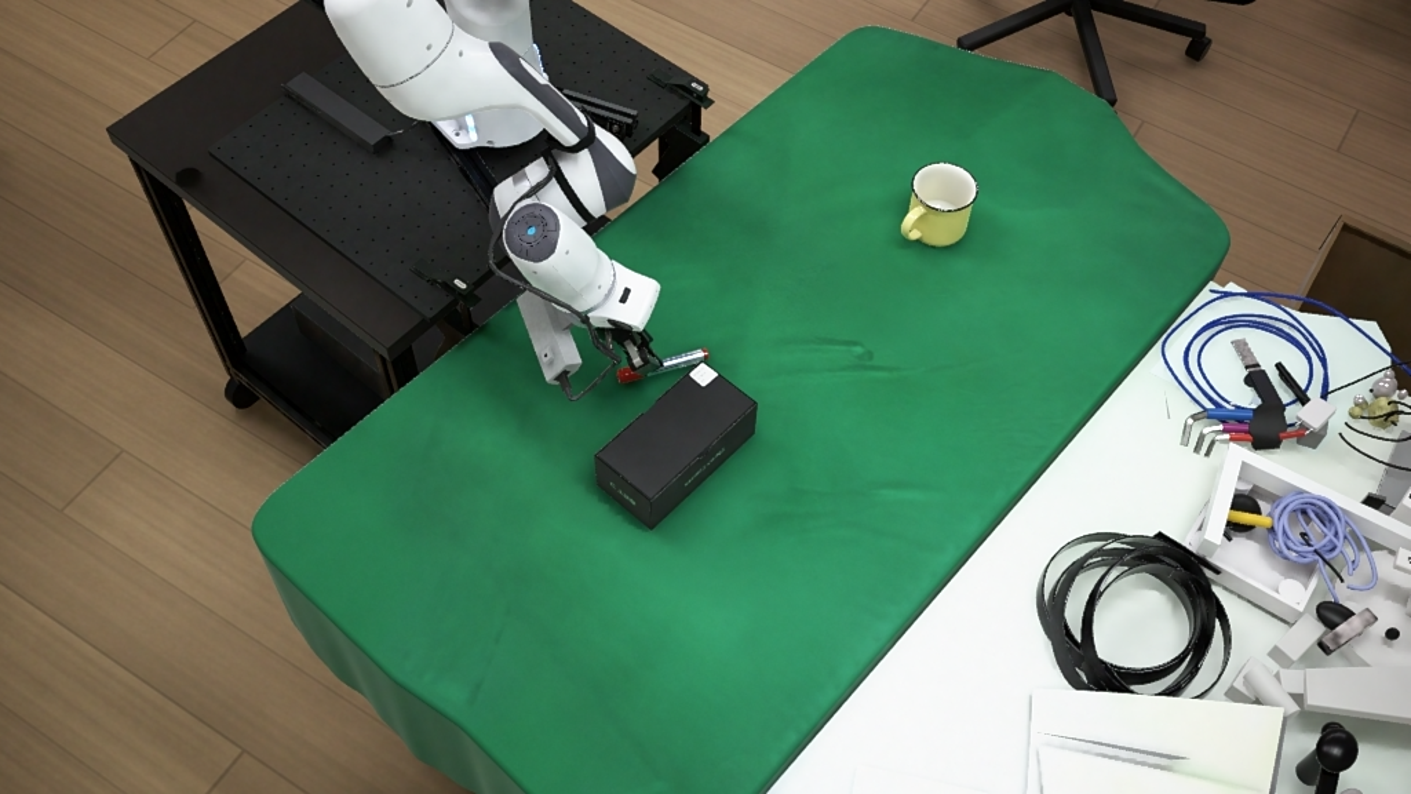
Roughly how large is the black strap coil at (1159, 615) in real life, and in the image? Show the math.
Actual span ~ 22.7 cm
Edges: (1037, 615), (1227, 615)
Apparent span = 1227 - 1037 = 190 px
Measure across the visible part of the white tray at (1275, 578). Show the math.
Actual span ~ 17.7 cm
Edges: (1266, 609), (1324, 486)
Apparent span = sqrt((1324 - 1266)**2 + (609 - 486)**2) = 136 px
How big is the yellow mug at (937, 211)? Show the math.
Actual span ~ 12.1 cm
Edges: (929, 245), (950, 164)
Apparent span = sqrt((950 - 929)**2 + (245 - 164)**2) = 84 px
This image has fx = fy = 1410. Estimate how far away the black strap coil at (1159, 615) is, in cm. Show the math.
Depth = focal length * actual span / apparent span = 1410 * 22.7 / 190 = 168.5 cm
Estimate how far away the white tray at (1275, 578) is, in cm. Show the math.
Depth = focal length * actual span / apparent span = 1410 * 17.7 / 136 = 183.5 cm
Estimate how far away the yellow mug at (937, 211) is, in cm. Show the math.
Depth = focal length * actual span / apparent span = 1410 * 12.1 / 84 = 203.1 cm
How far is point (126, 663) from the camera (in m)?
2.43
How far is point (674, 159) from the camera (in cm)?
227.9
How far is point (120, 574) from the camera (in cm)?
252.1
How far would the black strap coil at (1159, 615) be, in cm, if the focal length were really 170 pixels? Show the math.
Depth = focal length * actual span / apparent span = 170 * 22.7 / 190 = 20.3 cm
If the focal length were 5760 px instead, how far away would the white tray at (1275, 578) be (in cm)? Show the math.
Depth = focal length * actual span / apparent span = 5760 * 17.7 / 136 = 749.6 cm
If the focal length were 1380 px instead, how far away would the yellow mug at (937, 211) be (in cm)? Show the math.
Depth = focal length * actual span / apparent span = 1380 * 12.1 / 84 = 198.8 cm
